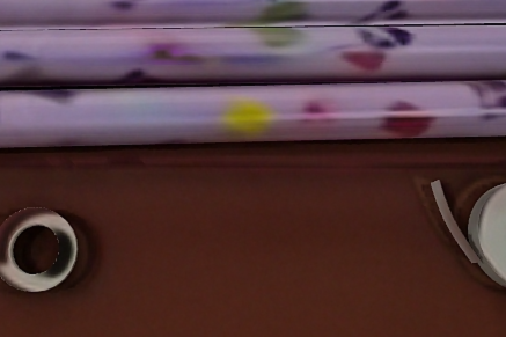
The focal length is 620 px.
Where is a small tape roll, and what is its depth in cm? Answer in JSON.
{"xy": [21, 217], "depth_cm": 30.9}
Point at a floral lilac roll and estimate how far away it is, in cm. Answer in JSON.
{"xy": [122, 112], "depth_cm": 30.7}
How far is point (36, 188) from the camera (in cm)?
32.4
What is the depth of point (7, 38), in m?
0.31
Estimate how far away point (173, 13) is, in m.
0.32
